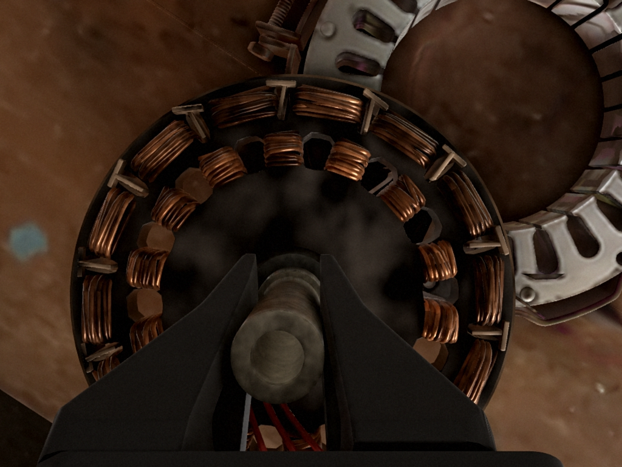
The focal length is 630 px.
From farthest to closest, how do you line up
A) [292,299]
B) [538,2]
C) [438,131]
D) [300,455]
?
1. [538,2]
2. [438,131]
3. [292,299]
4. [300,455]

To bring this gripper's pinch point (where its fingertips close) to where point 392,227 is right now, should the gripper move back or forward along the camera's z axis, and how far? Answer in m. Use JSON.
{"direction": "forward", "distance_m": 0.032}

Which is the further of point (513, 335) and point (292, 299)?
point (513, 335)

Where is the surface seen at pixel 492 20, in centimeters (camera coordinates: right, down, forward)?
(6.9, -8.0, 23.7)

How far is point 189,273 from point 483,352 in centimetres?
9.3

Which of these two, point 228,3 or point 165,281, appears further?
point 228,3

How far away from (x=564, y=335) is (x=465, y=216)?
88 mm

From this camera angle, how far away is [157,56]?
240 millimetres

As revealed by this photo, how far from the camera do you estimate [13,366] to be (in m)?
0.245

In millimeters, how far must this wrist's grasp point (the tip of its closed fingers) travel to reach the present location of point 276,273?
13

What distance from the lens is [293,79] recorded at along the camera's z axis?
0.193 m

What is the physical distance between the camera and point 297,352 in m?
0.130

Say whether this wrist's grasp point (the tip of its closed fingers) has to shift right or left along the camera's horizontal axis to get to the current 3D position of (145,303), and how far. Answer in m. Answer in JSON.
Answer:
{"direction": "left", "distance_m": 0.059}

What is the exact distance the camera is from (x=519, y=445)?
9.65 inches

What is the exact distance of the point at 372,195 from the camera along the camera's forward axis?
194 millimetres

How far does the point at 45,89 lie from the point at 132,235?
0.283 ft

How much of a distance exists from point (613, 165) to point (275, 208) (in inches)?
4.63

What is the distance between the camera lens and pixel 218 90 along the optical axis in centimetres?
19.3

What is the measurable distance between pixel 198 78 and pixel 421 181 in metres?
0.100

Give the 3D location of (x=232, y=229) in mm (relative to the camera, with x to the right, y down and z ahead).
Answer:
(-24, -1, 194)

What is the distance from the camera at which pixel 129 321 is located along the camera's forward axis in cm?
19.4

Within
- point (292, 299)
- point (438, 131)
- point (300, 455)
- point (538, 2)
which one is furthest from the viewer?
point (538, 2)

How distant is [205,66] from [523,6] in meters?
0.123

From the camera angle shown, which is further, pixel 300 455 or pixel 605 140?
pixel 605 140

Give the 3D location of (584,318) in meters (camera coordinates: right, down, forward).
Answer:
(0.106, 0.033, 0.244)

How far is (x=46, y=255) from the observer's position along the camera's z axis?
0.796ft

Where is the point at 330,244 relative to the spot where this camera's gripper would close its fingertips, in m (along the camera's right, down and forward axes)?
(0.012, -0.007, 0.032)
